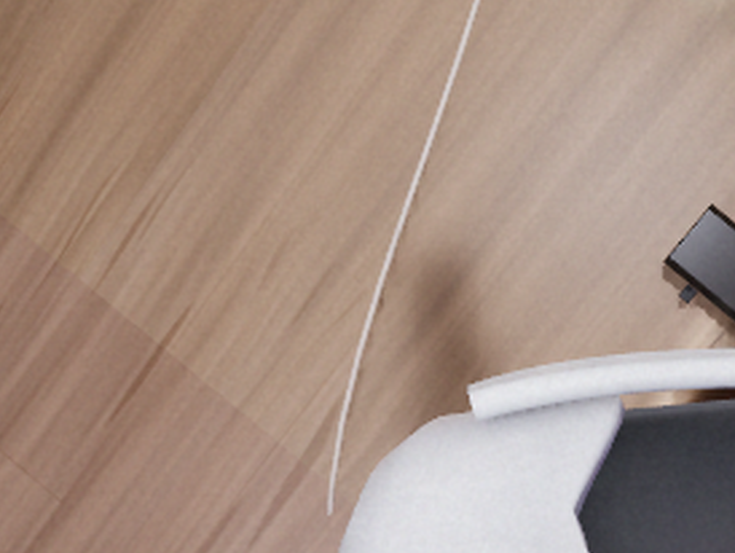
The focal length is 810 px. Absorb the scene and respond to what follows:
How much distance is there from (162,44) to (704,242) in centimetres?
68.6

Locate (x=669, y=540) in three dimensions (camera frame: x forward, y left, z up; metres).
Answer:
(0.122, -0.049, -0.043)

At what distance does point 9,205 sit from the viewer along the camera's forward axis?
44.10 inches

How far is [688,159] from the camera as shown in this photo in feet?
2.892

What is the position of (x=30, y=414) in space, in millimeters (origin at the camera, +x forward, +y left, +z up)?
(1111, 418, -184)

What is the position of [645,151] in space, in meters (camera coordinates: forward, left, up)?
(0.896, -0.319, 0.141)

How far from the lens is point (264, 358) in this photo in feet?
3.351

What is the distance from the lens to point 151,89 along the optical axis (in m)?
1.069

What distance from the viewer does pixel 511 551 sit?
12.6 cm

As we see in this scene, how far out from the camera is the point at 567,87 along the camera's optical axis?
0.923 metres

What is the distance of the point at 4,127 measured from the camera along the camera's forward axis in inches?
44.21

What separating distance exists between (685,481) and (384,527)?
0.171 feet

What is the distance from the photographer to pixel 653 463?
0.429 feet

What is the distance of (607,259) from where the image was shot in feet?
2.967
